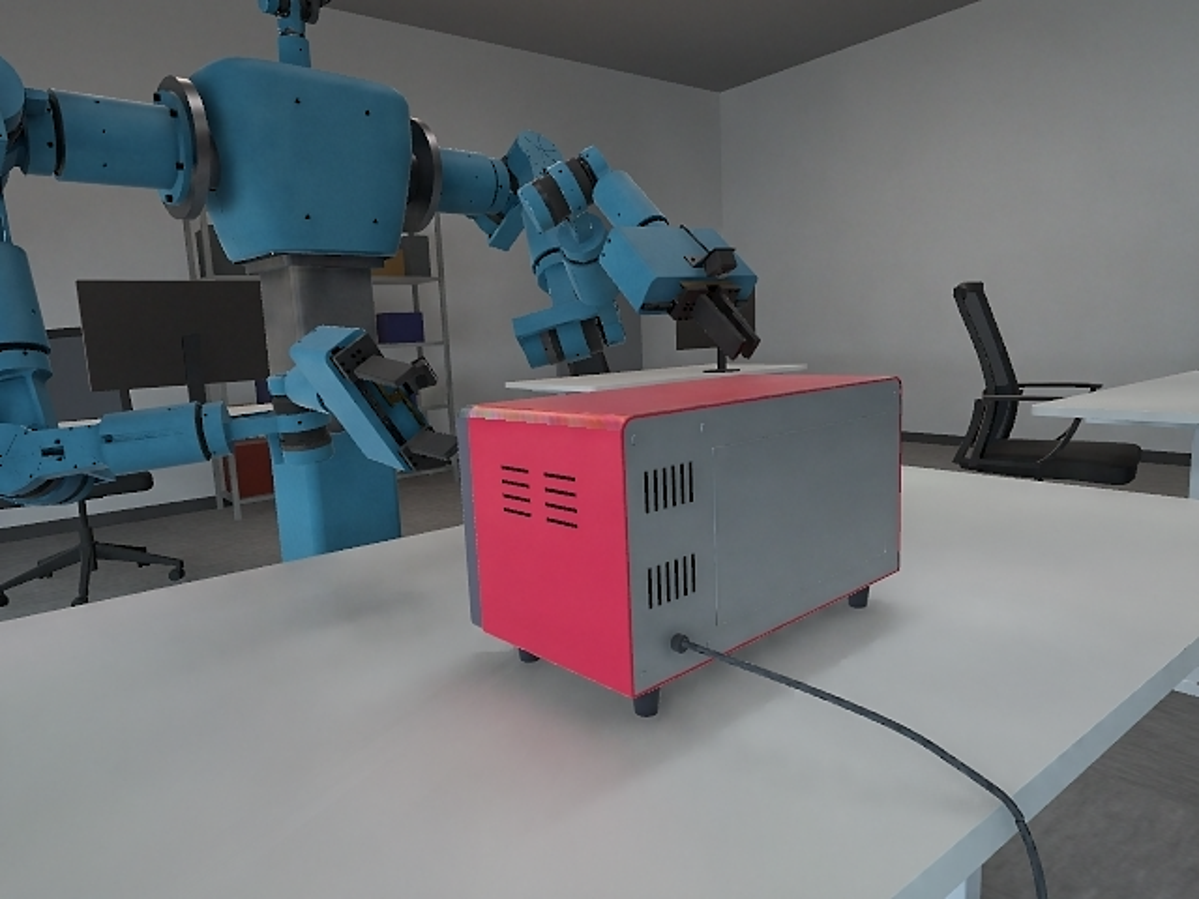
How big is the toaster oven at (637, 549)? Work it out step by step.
Actual size ≈ 37.0 cm
Opposite edges: (466, 562), (900, 530)
Apparent size = sqrt((900 - 466)^2 + (562 - 530)^2) = 435 px
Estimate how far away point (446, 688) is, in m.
0.571
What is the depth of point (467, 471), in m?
0.585
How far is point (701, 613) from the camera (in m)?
0.517
